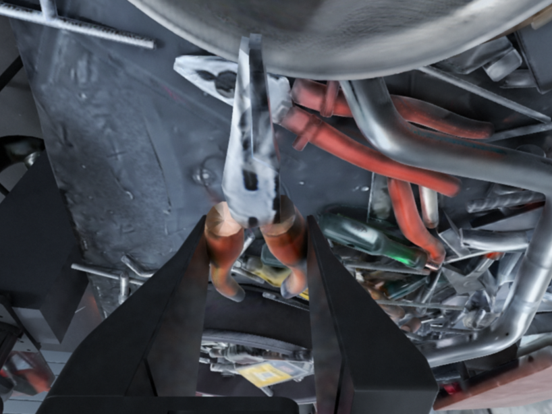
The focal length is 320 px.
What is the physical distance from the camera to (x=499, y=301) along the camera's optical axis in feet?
1.27

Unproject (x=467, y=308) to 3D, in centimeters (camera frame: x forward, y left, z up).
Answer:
(41.3, -24.1, -12.7)

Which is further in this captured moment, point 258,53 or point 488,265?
point 488,265

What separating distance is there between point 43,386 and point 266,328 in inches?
40.45

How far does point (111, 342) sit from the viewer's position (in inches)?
3.50

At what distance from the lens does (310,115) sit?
200mm

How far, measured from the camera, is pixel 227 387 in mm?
499

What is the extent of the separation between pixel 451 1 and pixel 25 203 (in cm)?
67.0

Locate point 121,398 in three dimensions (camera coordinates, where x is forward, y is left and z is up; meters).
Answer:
(0.076, 0.035, -0.044)

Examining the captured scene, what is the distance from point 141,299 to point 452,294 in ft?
1.23

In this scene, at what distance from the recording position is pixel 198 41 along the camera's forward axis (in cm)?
9.7

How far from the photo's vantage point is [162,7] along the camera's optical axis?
3.59 inches

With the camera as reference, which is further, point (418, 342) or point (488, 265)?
point (418, 342)

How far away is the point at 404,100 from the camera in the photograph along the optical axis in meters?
0.20

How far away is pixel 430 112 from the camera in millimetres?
206

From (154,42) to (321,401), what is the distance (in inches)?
7.75

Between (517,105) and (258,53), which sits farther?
(517,105)
